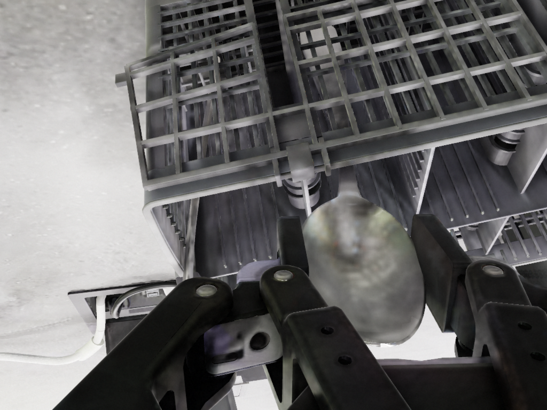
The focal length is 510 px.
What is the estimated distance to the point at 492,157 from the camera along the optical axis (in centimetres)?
24.5

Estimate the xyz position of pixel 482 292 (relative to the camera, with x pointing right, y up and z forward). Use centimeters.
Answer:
(4.7, -2.0, 11.6)

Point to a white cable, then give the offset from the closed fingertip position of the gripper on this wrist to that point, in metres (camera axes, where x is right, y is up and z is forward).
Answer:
(98, 340), offset (-0.226, -0.142, 0.407)

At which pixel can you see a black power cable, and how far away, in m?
[119, 304], 0.523 m

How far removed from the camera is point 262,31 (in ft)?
0.89

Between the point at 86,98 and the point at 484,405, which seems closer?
the point at 484,405

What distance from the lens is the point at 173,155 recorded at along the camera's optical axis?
0.24 metres

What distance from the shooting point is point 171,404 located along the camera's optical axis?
103mm

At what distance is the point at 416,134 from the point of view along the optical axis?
174 millimetres

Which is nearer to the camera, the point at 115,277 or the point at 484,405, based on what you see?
the point at 484,405

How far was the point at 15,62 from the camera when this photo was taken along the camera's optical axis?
26.3 centimetres

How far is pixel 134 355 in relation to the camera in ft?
0.32

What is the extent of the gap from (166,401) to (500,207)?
0.19m

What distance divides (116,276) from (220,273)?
0.981 feet

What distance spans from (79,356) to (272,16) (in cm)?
48.3

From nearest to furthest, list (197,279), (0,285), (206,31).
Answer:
(197,279) → (206,31) → (0,285)

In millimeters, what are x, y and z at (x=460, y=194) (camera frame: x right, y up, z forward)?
(89, 5, 242)

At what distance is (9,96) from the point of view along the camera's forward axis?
11.12 inches

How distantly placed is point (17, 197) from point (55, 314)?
0.24m
